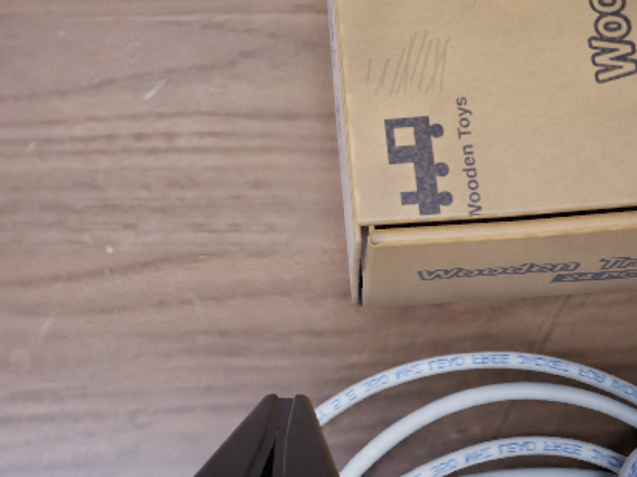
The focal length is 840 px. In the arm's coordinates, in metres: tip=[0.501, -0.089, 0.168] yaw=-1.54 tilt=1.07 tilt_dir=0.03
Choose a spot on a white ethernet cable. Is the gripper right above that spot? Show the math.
White ethernet cable: pixel (585, 374)
Spot straight below the gripper: (309, 450)
Gap right in the image ≈ 0.080 m
Gap up in the image ≈ 0.022 m
Image right, in the arm's axes = (cos(yaw), sin(yaw)) = (cos(-1.54), sin(-1.54)) = (0.031, -1.000)
Image up, in the arm's axes = (-sin(yaw), cos(yaw)) = (1.000, 0.031)
Move = gap right × image right + gap up × image up = 0.080 × (0.031, -1.000) + 0.022 × (1.000, 0.031) = (0.024, -0.079) m
Target = tip + move = (0.501, -0.089) + (0.024, -0.079) = (0.525, -0.168) m
Length of the move = √(0.024² + (-0.079)²) = 0.083 m
Lined up (within 0.02 m)? 0.083 ≥ 0.02, so no
